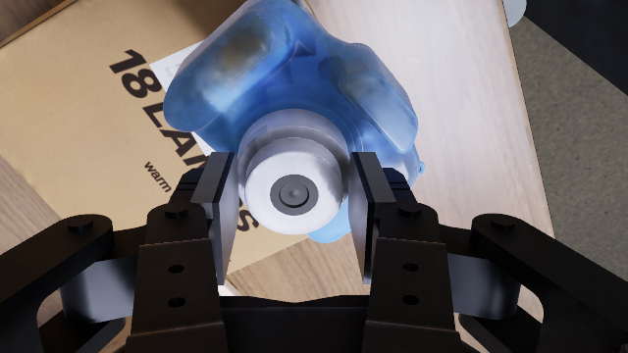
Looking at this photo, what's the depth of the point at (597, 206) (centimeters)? Approximately 146.8 cm
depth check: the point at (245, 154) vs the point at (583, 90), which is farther The point at (583, 90)
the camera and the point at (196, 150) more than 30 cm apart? No
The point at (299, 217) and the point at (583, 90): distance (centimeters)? Approximately 131.4 cm
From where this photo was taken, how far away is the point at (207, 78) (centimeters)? Approximately 15.2 cm
